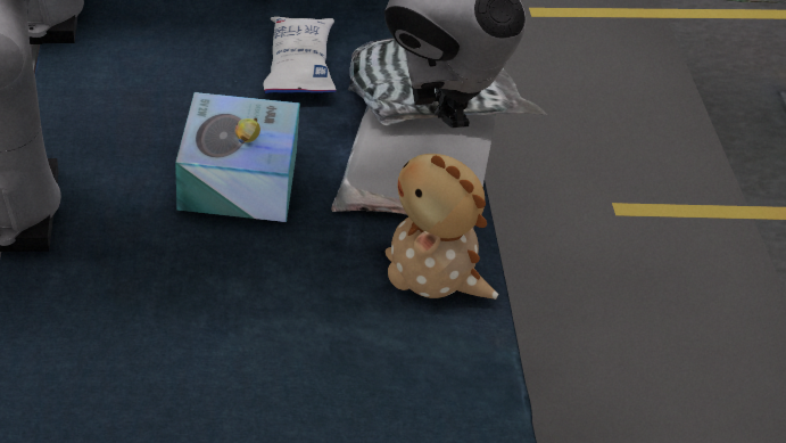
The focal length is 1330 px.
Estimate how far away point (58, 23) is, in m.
2.267
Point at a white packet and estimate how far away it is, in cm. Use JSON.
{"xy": [306, 37], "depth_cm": 220.6}
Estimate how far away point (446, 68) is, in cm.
183.4
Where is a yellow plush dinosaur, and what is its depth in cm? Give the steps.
Location: (432, 182)
Edge pixels: (441, 155), (441, 296)
Span in the image = 296 - 155 = 141 px
True span ≈ 20.0 cm
Depth = focal length * true span / span in the image = 1330 * 20.0 / 141 = 188.7 cm
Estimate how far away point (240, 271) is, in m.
1.881
